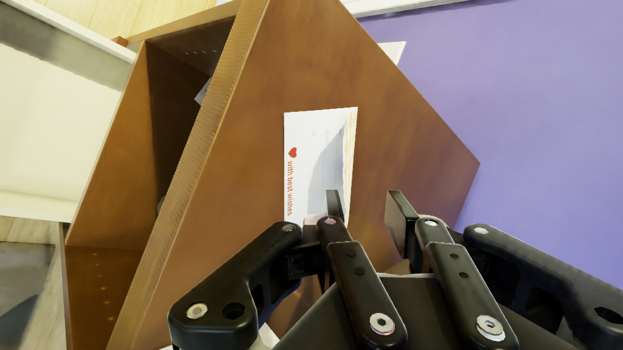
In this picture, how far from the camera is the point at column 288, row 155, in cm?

Maybe 18.5cm.

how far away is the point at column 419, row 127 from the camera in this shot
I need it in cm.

28.6cm or so.

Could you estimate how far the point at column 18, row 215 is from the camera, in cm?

It's roughly 42.9cm from the lens.

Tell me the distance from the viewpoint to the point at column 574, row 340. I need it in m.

The camera is 0.079m from the point at column 574, row 340.

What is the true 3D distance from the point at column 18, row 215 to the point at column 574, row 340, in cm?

approx 61.9cm

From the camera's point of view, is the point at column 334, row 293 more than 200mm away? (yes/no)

No.

